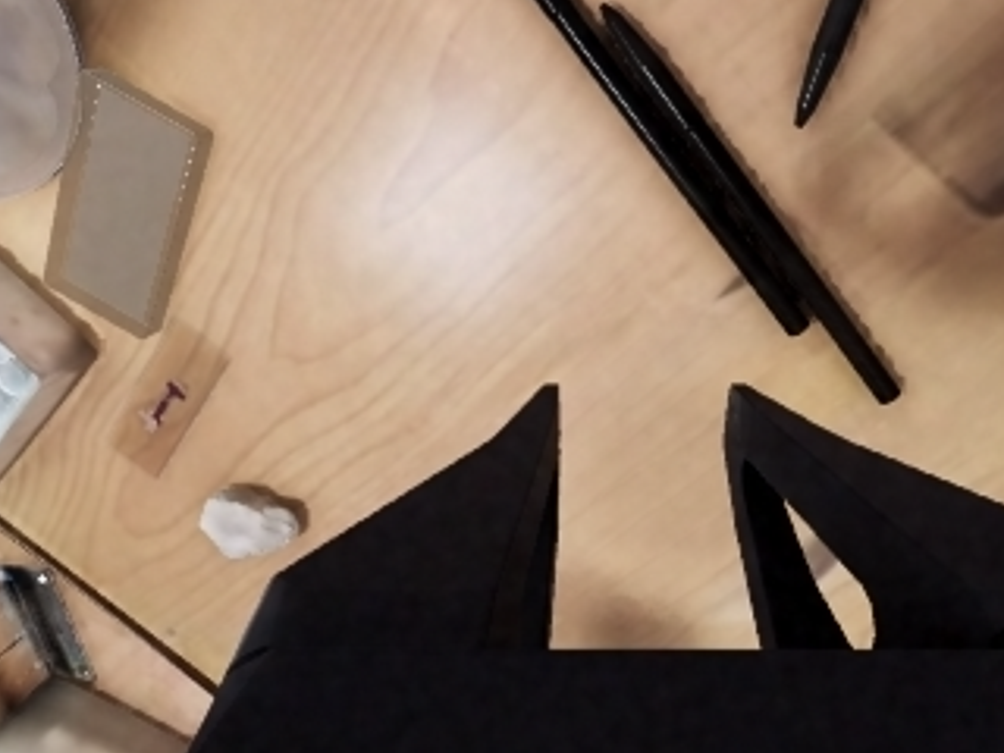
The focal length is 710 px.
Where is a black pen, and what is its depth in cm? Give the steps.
Pixel: (635, 51)
Endpoints: (602, 3), (894, 401)
Apparent size = √((894 - 602)² + (401 - 3)²) = 494 px
Physical size ≈ 14.2 cm
Distance from the camera = focal length × physical size / apparent size = 710 × 14.2 / 494 = 20.4 cm
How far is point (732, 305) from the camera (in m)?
0.219
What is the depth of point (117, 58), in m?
0.228
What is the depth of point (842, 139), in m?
0.195
